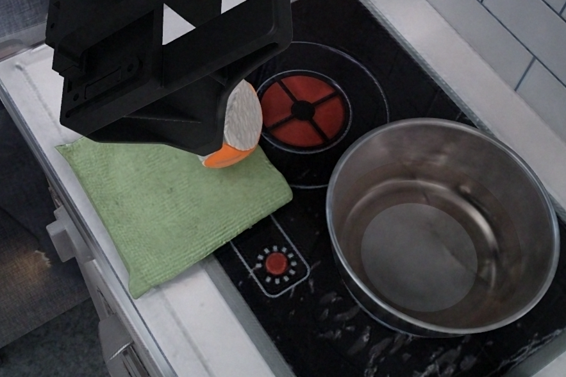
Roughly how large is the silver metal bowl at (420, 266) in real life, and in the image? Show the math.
True size ≈ 11.9 cm
Edges: (331, 246), (553, 204)
Size in the image = √((553 − 331)² + (246 − 204)²) = 226 px
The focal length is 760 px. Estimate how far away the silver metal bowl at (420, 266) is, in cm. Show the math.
Depth = focal length × true size / size in the image = 760 × 11.9 / 226 = 40.0 cm
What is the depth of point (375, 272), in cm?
41.8
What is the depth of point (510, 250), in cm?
41.7
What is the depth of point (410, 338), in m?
0.401
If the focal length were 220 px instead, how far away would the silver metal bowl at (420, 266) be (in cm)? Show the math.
Depth = focal length × true size / size in the image = 220 × 11.9 / 226 = 11.6 cm
